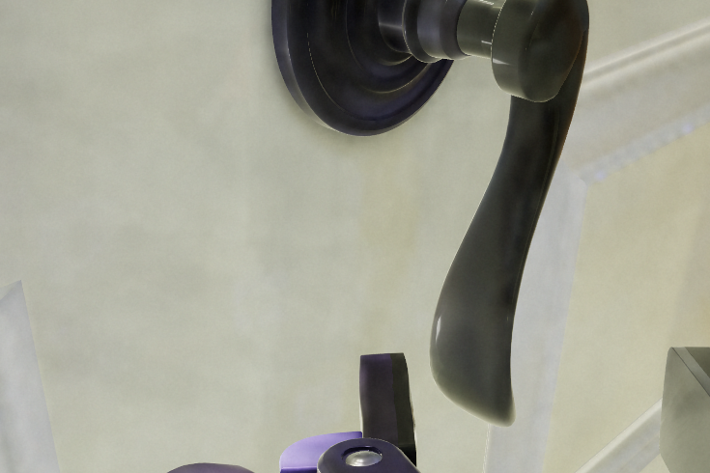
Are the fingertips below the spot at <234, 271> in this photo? Yes.
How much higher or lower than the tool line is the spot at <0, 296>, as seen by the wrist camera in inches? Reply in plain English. 0.5 in up in the wrist view.
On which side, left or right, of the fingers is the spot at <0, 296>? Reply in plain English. Hmm, left.
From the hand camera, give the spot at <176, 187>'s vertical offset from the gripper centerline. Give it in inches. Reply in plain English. Estimate: 1.1 in up.
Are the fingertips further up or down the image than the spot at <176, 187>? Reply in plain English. The fingertips are further down in the image.
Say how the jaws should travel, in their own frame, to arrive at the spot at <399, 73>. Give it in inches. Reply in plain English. Move 0.8 in left, 1.9 in up and 3.5 in forward.
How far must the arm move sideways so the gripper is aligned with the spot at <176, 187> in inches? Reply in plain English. Roughly 2.8 in left for the spot at <176, 187>.
